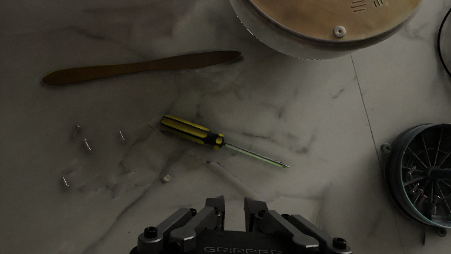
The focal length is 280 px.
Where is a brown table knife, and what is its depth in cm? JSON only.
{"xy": [164, 62], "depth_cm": 31.5}
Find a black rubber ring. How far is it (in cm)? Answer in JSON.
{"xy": [442, 60], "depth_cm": 33.0}
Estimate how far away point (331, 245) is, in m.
0.115
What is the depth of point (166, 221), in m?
0.130
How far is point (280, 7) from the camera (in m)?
0.226
